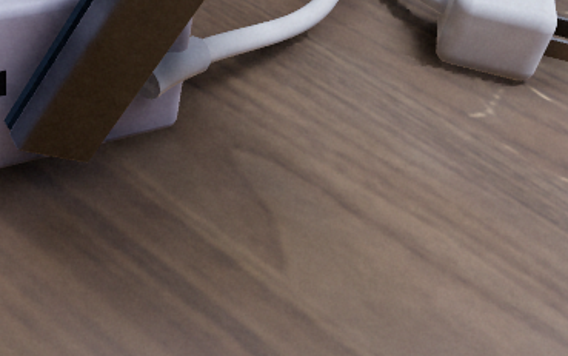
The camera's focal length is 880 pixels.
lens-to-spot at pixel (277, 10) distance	273 mm.
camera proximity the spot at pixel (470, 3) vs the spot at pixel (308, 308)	The spot at pixel (308, 308).
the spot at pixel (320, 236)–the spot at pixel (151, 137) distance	50 mm.
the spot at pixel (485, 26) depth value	257 mm.
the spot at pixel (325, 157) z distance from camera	230 mm.
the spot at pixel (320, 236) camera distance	210 mm.
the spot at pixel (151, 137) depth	222 mm.
